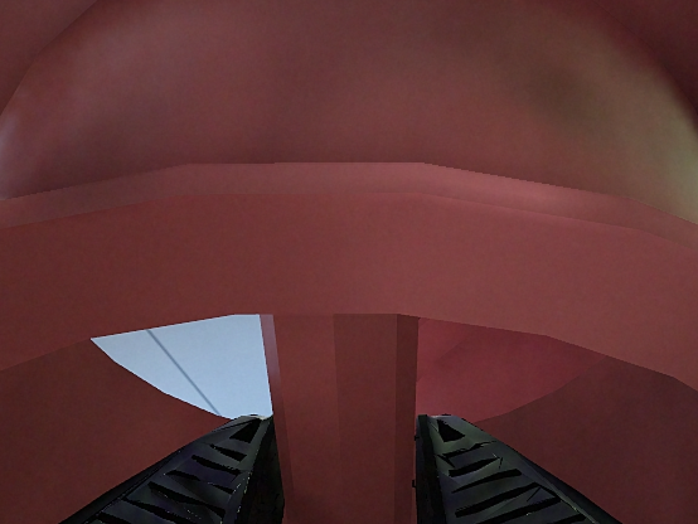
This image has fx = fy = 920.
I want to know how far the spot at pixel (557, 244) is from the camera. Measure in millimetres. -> I'd say 54 millimetres.
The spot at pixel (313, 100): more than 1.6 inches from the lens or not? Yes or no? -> yes
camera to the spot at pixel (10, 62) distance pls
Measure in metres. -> Looks like 0.109 metres.
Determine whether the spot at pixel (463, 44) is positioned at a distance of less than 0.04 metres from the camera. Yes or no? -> no
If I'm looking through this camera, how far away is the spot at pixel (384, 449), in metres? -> Its depth is about 0.091 metres.
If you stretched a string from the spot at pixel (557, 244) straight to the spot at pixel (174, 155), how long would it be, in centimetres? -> My estimate is 3.2 centimetres.
